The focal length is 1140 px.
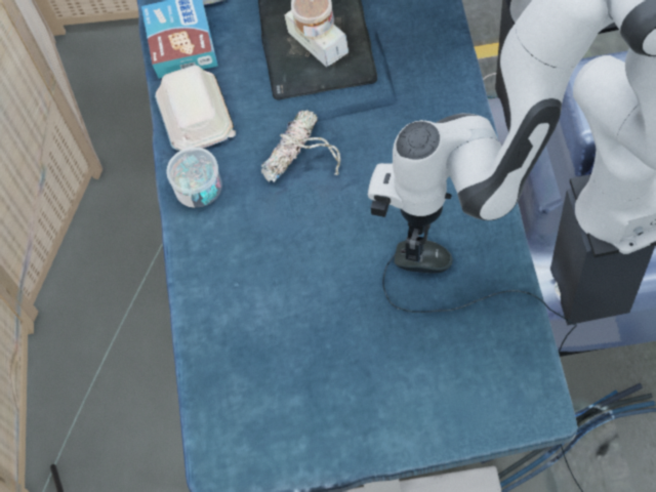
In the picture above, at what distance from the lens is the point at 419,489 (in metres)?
2.739

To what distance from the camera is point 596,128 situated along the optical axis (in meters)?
1.933

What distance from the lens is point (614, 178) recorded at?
199.6 cm

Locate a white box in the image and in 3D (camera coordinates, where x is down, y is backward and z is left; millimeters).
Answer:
(331, 50), at (-406, -2374, -7)

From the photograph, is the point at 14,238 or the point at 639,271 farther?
the point at 14,238

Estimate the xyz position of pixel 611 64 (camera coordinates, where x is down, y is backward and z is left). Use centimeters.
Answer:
(-30.2, -189.4, -47.0)

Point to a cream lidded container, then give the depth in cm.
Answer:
(194,87), 233.5 cm

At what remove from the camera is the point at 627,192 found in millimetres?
2021

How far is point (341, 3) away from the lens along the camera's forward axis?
247.9cm

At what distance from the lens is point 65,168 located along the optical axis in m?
3.035

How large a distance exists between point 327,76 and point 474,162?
0.666m

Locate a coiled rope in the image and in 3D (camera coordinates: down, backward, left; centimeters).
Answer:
(299, 132), at (-22.8, -230.1, 5.7)

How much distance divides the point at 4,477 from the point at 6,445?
89mm

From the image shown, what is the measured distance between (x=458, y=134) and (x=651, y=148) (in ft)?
1.028

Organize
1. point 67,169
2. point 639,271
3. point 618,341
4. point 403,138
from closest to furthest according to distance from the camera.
point 403,138
point 639,271
point 618,341
point 67,169

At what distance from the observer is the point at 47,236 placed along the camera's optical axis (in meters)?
3.029

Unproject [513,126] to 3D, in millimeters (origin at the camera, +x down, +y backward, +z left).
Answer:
(-180, -1721, -279)

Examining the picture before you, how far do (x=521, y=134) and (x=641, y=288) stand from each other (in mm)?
930

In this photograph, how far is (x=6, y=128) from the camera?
2.690 meters

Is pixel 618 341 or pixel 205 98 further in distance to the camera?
pixel 618 341
